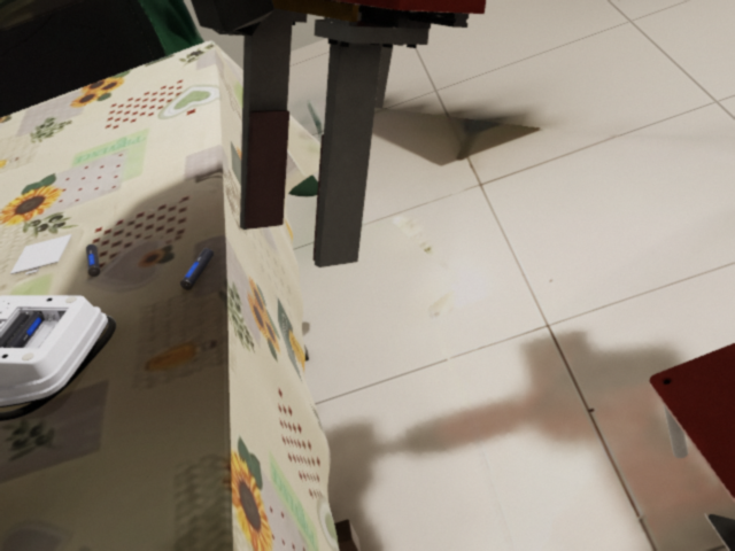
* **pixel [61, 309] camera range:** 75 cm
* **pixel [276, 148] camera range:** 45 cm
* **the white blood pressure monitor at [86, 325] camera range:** 74 cm
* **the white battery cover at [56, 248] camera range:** 91 cm
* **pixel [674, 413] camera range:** 120 cm
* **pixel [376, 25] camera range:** 37 cm
